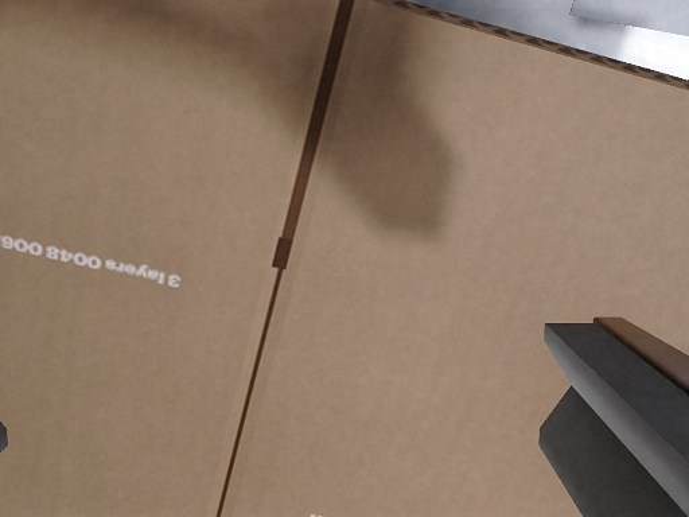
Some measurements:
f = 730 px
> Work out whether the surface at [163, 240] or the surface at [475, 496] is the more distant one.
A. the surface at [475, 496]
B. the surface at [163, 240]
A.
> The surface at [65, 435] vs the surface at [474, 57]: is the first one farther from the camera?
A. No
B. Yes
B.
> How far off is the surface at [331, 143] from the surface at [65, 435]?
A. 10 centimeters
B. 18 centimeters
A.
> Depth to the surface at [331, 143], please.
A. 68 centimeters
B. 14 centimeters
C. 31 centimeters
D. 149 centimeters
B.
